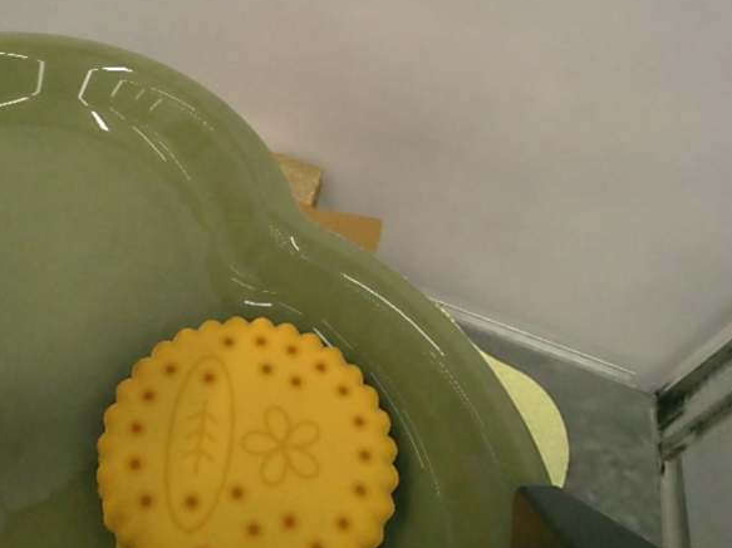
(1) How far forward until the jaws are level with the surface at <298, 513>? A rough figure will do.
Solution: 3 centimeters along the approach axis.
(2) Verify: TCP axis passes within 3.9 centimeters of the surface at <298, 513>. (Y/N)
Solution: Y
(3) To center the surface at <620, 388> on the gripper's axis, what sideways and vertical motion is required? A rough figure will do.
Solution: The gripper should go 21 centimeters to the right and 15 centimeters down.
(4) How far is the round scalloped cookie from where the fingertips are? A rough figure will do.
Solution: My estimate: 4 centimeters.
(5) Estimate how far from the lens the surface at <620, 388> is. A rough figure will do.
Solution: Roughly 44 centimeters.
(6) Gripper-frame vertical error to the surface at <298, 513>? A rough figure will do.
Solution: The TCP, moving up or down in the gripper's frame to center on the surface at <298, 513>, needs to go 2 centimeters down.
